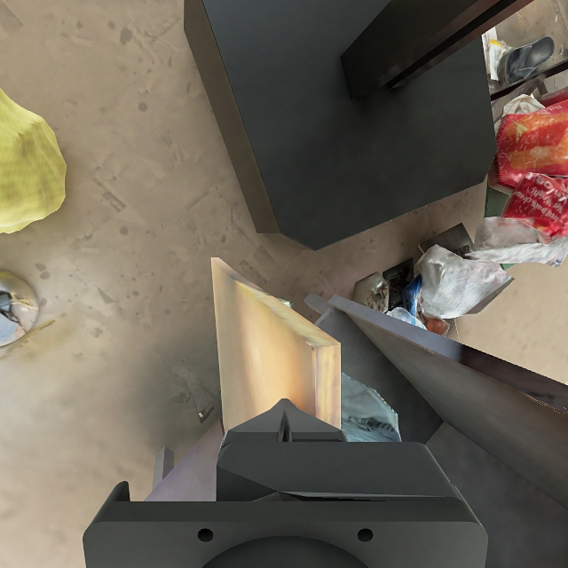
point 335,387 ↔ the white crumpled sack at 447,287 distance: 92.9 cm
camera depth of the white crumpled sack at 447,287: 94.1 cm
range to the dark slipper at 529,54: 105.7 cm
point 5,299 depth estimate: 66.0 cm
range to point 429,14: 41.3 cm
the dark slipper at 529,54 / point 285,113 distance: 107.5 cm
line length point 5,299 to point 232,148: 59.5 cm
